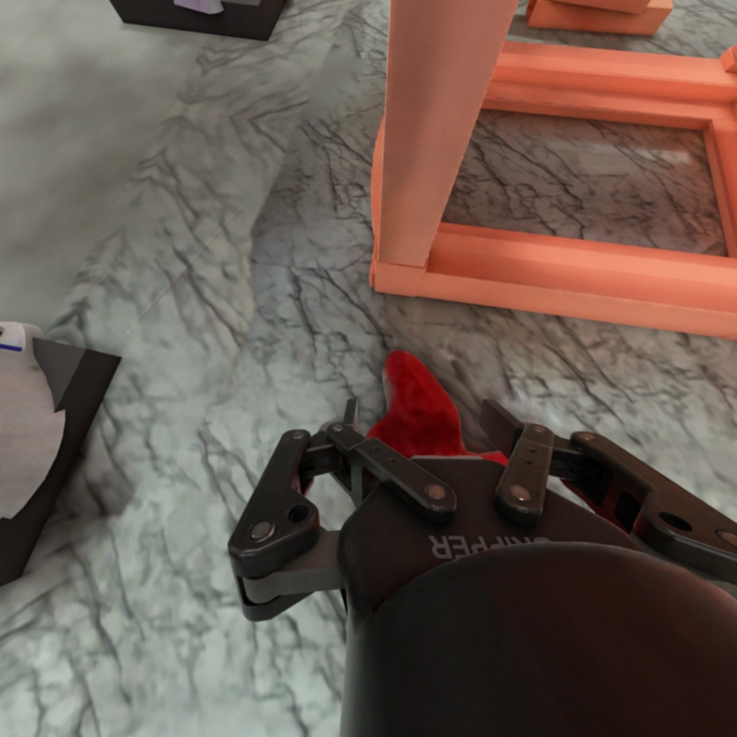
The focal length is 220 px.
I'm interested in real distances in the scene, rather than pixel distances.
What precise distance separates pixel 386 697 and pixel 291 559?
0.040m

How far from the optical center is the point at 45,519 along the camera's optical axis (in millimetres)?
168

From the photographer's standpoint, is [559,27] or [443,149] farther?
[559,27]

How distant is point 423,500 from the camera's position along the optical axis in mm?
64

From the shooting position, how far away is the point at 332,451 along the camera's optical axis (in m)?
0.107

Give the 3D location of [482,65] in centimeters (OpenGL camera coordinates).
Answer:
(3.7, 9.9, -7.2)

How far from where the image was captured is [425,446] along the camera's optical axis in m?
0.148

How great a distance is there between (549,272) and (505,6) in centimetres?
15.4

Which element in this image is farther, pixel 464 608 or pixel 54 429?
pixel 54 429

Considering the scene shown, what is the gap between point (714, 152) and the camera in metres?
0.232

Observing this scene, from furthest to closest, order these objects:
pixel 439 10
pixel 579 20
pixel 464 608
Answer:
pixel 579 20, pixel 439 10, pixel 464 608

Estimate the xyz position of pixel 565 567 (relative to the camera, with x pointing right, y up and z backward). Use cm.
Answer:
(2.7, -2.8, -3.1)

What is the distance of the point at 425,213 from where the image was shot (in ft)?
0.410

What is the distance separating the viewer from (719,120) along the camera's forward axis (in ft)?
0.723

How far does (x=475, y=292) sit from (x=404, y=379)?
9.9 centimetres

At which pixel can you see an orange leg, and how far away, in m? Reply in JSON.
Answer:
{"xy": [458, 34], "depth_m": 0.067}

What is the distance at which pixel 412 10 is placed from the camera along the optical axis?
64 millimetres

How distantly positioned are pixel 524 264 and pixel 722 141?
26.5 centimetres
